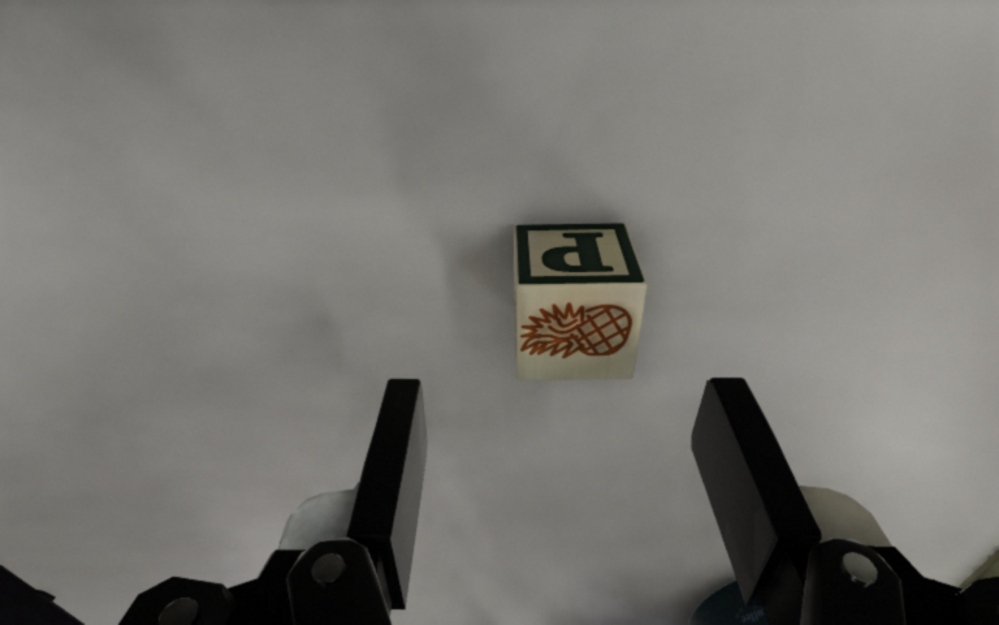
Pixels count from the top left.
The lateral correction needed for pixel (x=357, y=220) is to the left.
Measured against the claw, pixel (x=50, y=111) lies left.
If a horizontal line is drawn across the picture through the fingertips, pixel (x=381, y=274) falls above it.
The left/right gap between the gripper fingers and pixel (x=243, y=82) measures 72 millimetres left.
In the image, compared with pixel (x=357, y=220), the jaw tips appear lower.
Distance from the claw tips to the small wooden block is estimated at 29 millimetres.
